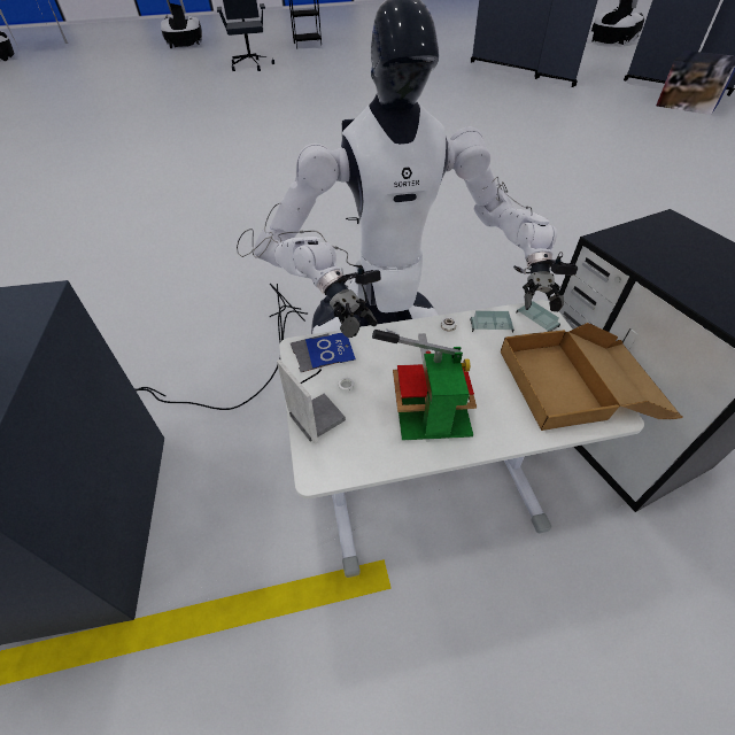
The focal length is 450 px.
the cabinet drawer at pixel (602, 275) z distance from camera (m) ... 1.55
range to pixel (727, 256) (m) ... 1.49
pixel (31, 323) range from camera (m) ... 1.28
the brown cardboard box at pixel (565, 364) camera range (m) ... 1.41
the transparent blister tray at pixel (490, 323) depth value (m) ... 1.50
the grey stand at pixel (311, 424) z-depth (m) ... 1.15
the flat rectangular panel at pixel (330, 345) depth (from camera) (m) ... 1.49
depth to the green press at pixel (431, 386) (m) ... 1.13
